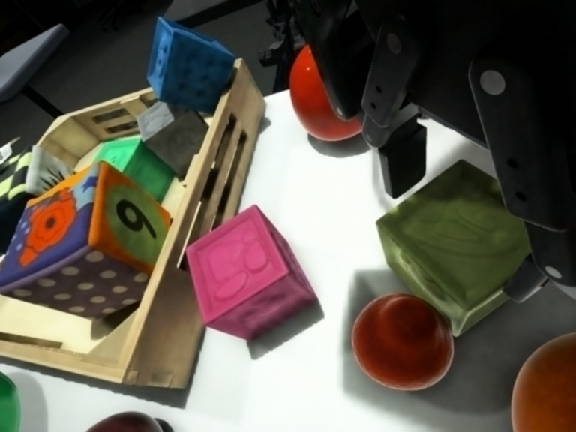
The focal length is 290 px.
### Where along the depth axis is the blue cube at column 175, row 66, counting from the camera in millimetres?
238 millimeters or so.

### Ignore everything else; how wide is the blue cube at column 175, row 66 in millimetres?
Approximately 75 millimeters.

### which one is more distant the pink cube at column 232, row 265 or the swivel chair at column 38, row 54
The swivel chair is further away.

